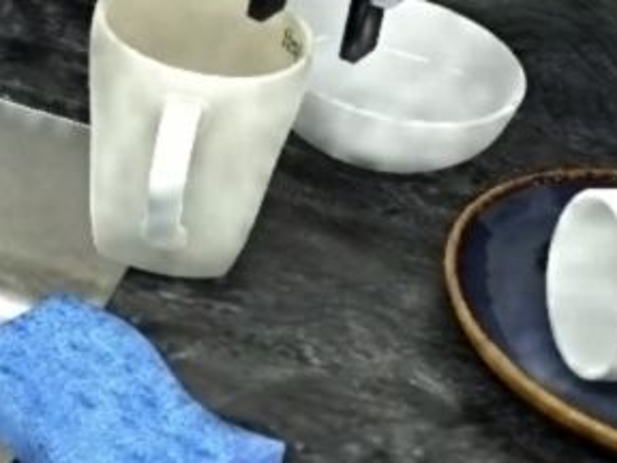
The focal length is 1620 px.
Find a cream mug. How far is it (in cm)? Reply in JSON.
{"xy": [166, 144], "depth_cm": 62.2}
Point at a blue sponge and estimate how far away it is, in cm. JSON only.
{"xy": [78, 371], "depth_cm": 61.1}
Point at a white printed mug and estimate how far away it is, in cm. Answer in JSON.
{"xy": [613, 311], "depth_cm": 72.5}
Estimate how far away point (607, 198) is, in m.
0.670
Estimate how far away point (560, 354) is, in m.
0.711
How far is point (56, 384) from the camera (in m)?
0.602
